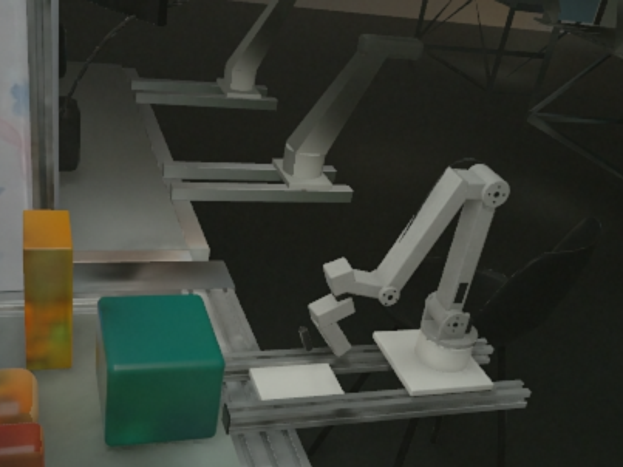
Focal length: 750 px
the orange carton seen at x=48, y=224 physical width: 6.0 centimetres.
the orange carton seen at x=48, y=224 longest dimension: 21.5 centimetres.
